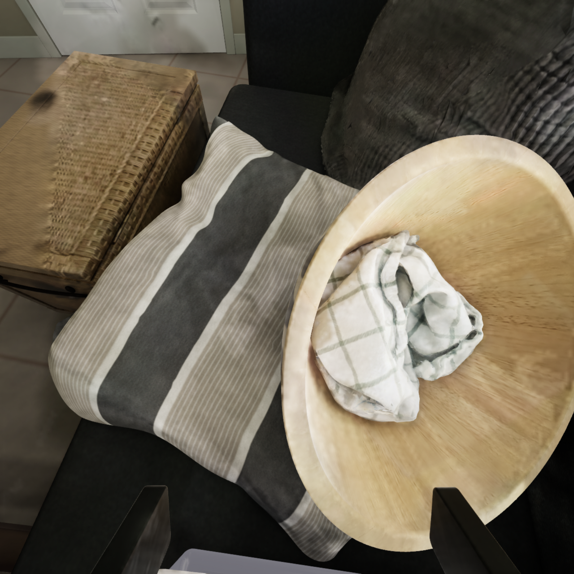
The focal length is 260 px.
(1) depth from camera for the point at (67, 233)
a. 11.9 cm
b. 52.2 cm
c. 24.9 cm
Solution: b
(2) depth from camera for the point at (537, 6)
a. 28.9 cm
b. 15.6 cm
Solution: a
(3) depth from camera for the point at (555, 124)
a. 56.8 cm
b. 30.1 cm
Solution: b
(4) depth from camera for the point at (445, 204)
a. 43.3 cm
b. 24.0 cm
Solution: b
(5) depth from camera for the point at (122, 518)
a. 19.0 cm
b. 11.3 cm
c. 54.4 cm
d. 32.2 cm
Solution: d
